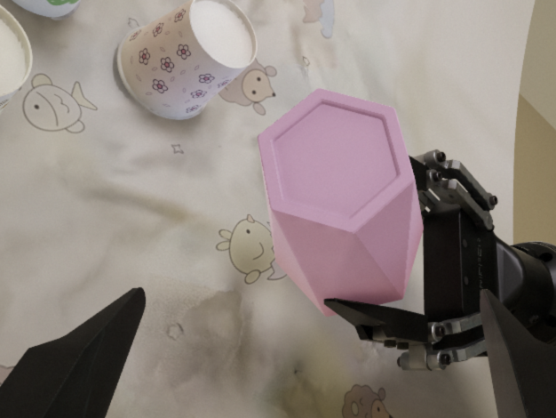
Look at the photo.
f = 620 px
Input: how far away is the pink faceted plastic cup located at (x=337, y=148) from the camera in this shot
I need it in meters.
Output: About 0.205 m.
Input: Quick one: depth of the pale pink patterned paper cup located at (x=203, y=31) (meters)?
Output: About 0.409 m.
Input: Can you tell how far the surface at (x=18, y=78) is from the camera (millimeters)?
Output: About 322 mm.
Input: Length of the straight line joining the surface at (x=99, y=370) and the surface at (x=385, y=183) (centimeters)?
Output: About 10.0 cm.
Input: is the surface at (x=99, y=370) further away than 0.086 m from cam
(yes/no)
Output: Yes.
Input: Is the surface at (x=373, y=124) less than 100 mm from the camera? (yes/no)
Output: No.
